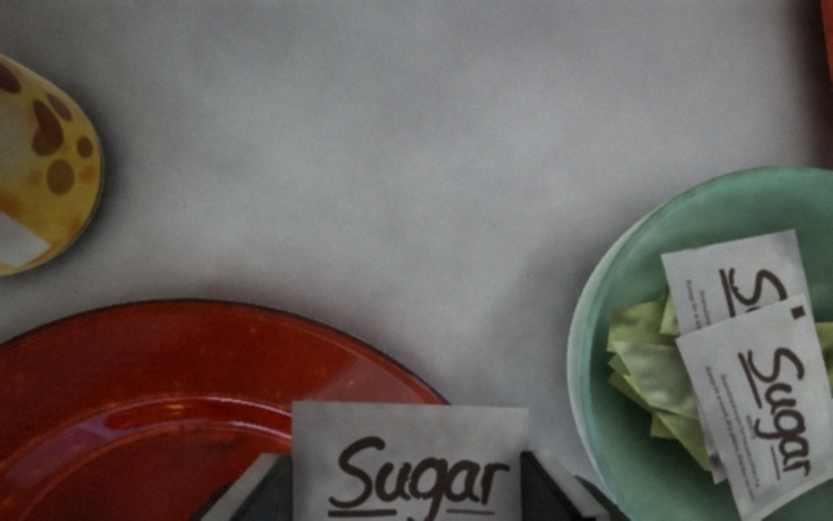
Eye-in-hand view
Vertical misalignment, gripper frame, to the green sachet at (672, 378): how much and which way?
1.9 cm up.
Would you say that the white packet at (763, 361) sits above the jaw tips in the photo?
Yes.
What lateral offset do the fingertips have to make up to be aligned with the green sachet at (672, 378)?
8.0 cm right.
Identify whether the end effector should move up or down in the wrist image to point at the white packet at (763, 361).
Up.
